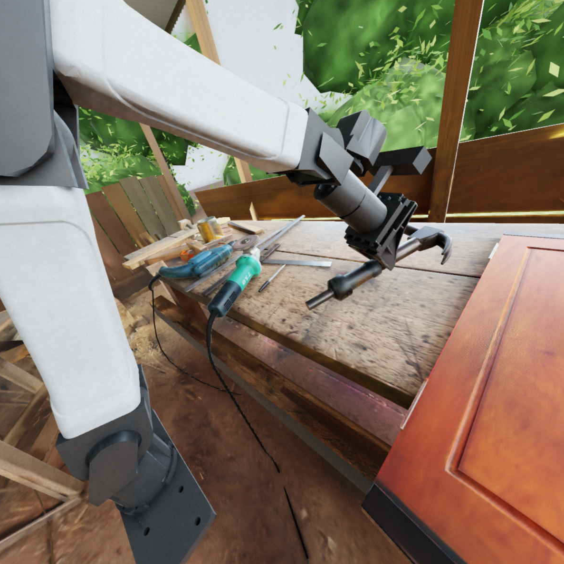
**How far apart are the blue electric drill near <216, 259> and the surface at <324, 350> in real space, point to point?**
0.546 meters

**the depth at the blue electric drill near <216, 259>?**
0.774 meters

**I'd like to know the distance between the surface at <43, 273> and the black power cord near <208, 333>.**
0.383 meters

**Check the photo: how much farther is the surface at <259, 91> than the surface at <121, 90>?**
0.048 meters

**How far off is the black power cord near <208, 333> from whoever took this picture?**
0.501 meters

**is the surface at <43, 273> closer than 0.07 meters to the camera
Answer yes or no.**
No

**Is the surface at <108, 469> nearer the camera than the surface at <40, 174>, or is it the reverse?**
The surface at <40, 174>

